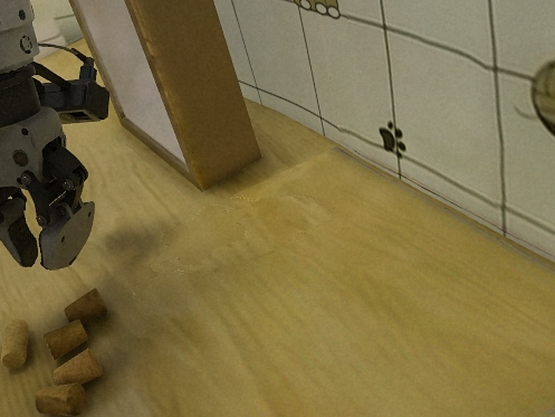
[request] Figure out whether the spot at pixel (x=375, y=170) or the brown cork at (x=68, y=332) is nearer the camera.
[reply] the brown cork at (x=68, y=332)
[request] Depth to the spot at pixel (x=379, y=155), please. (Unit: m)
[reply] 0.646 m
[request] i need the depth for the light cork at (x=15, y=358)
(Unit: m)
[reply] 0.550 m
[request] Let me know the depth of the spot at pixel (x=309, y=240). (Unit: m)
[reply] 0.596 m
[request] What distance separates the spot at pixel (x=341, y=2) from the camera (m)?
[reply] 0.586 m
